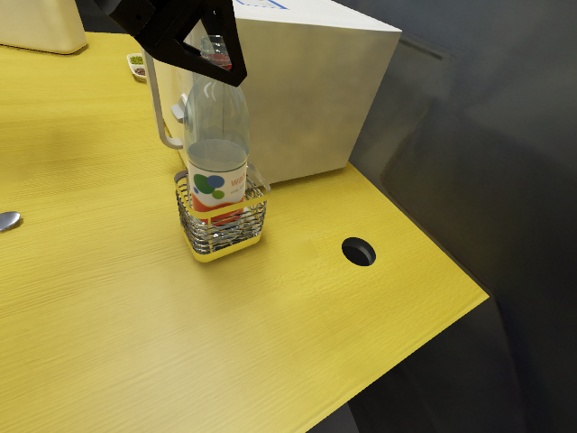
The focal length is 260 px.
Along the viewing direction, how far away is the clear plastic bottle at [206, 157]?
Approximately 24.6 centimetres.
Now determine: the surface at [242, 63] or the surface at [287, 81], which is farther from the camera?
The surface at [287, 81] lies farther out.
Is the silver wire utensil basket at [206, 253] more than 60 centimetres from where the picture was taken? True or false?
False.
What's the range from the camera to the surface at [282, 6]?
Looks like 33.2 centimetres.
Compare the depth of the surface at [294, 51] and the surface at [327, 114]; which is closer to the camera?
The surface at [294, 51] is in front.
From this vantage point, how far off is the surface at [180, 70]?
Maybe 31.8 centimetres.
